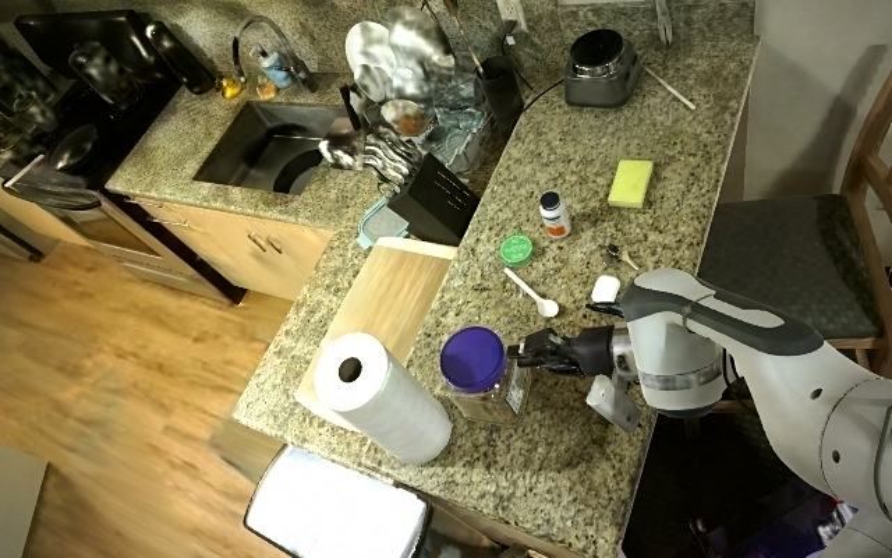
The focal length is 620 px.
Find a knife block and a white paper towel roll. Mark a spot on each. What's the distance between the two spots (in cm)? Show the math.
Knife block: at (429, 222), depth ~ 147.4 cm
White paper towel roll: at (342, 367), depth ~ 98.9 cm
Offset in the image plane ~ 30.5 cm
Depth offset = 147.4 - 98.9 = 48.5 cm
Total distance = sqrt(offset in the image plane**2 + depth offset**2) = sqrt(30.5**2 + 48.5**2) = 57.3 cm
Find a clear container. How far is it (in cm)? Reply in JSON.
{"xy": [492, 403], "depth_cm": 103.3}
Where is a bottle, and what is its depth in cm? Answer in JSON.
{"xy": [556, 218], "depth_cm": 125.9}
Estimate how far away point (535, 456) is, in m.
1.087
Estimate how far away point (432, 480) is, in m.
1.129
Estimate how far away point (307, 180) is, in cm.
218.2
